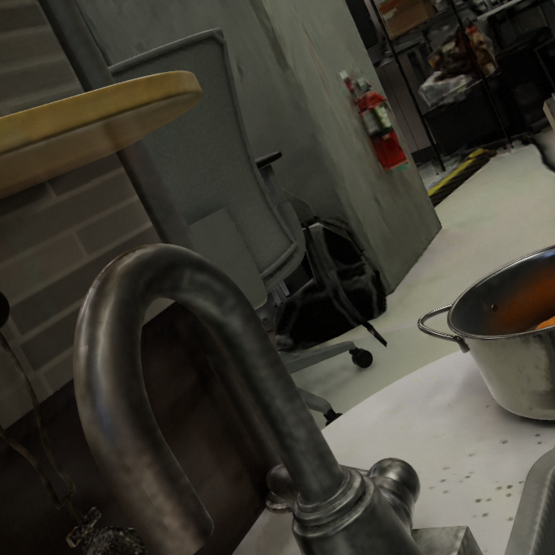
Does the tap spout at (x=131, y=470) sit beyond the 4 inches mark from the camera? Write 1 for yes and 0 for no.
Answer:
1
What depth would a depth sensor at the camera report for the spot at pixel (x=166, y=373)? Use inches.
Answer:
16.7 inches
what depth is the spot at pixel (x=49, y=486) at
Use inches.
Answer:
11.4 inches
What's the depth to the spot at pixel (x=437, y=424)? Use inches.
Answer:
18.0 inches
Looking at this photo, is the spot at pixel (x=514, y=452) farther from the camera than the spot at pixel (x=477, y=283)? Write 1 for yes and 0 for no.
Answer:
0
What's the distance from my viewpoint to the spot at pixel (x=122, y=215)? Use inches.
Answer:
15.5 inches
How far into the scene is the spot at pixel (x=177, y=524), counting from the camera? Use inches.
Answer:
7.9 inches
